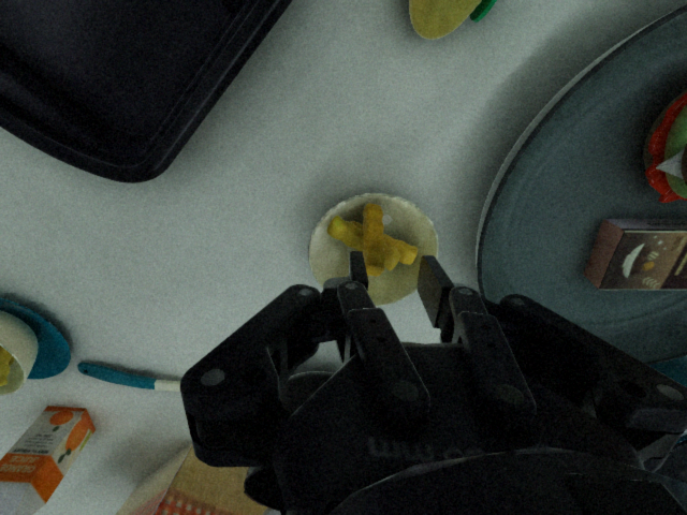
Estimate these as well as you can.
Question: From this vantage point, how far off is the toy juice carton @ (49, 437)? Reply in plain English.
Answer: In camera coordinates, the toy juice carton @ (49, 437) has a depth of 309 millimetres.

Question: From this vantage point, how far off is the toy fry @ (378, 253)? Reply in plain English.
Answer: In camera coordinates, the toy fry @ (378, 253) has a depth of 191 millimetres.

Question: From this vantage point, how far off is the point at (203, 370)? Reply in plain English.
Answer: In camera coordinates, the point at (203, 370) has a depth of 83 millimetres.

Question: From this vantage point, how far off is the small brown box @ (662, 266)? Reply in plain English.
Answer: In camera coordinates, the small brown box @ (662, 266) has a depth of 221 millimetres.

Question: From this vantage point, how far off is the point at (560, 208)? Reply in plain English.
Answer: In camera coordinates, the point at (560, 208) has a depth of 219 millimetres.

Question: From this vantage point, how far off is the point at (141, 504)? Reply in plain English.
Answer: In camera coordinates, the point at (141, 504) has a depth of 341 millimetres.

